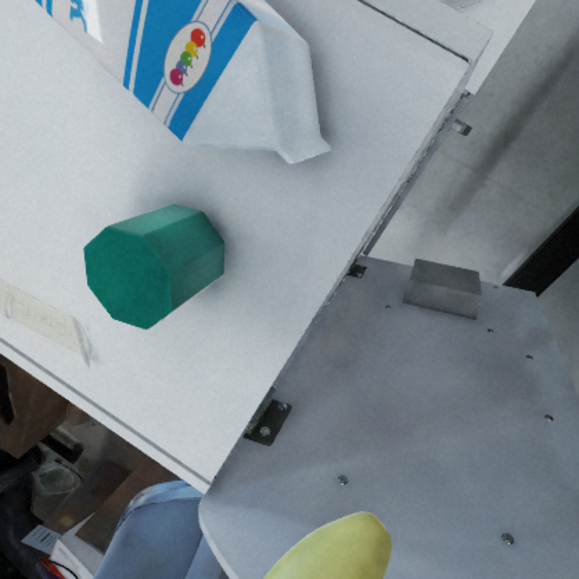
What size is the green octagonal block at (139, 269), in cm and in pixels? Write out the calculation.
Physical size ≈ 5.2 cm
Edges: (98, 299), (209, 219)
Size in the image = √((209 − 98)² + (299 − 219)²) = 137 px
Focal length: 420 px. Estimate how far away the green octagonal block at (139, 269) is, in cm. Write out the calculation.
Depth = focal length × physical size ÷ size in the image = 420 × 5.2 ÷ 137 = 15.9 cm
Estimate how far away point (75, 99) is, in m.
0.175
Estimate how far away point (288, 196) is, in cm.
16.1
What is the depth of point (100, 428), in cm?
164.5
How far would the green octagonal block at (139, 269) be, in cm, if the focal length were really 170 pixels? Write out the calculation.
Depth = focal length × physical size ÷ size in the image = 170 × 5.2 ÷ 137 = 6.5 cm
